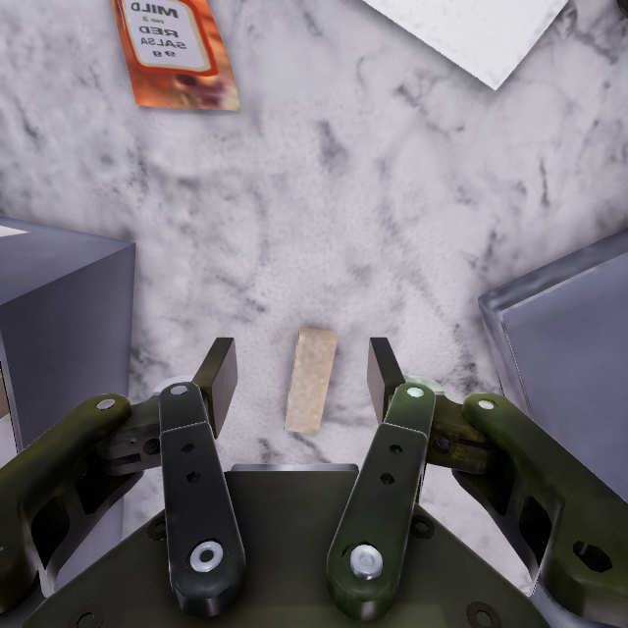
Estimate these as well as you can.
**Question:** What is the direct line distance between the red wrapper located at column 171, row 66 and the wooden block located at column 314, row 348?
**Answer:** Roughly 17.7 centimeters.

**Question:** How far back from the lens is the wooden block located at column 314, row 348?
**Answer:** Roughly 25.2 centimeters.

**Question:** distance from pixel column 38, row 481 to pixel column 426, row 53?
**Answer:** Roughly 24.6 centimeters.

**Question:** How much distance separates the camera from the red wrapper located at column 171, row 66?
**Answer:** Roughly 19.9 centimeters.

